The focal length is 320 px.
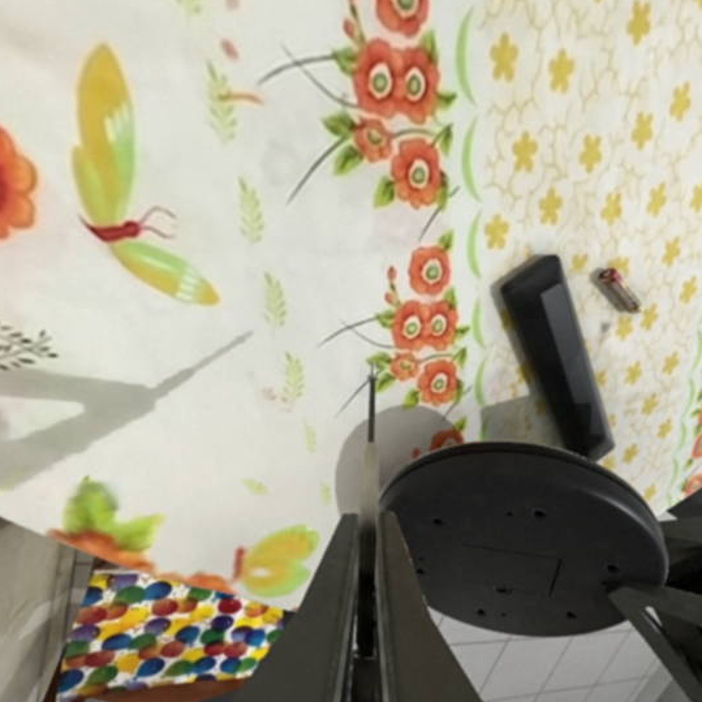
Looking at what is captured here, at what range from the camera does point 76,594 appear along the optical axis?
969mm

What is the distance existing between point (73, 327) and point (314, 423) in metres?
0.129

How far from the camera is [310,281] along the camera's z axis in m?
0.171

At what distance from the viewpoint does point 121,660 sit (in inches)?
20.96

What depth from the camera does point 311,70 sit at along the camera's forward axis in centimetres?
14.4

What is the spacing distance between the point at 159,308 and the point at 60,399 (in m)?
0.067

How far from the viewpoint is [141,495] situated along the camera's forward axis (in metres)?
0.186

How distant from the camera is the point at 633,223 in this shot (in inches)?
8.04

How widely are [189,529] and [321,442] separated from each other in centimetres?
9.6

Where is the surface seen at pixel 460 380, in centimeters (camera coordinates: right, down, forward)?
(7.4, 2.0, 21.1)

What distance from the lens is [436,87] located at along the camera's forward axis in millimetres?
157

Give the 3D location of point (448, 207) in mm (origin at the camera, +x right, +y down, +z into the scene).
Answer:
(55, -79, 175)

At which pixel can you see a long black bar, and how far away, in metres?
(561, 377), 0.208 metres

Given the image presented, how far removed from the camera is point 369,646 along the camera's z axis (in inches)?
3.08

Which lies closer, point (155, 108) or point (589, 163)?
point (155, 108)

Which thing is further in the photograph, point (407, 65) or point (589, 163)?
point (589, 163)

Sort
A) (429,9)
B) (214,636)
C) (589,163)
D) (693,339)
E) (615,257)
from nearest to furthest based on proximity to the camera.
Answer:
(429,9) → (589,163) → (615,257) → (693,339) → (214,636)

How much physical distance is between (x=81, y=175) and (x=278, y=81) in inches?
3.66
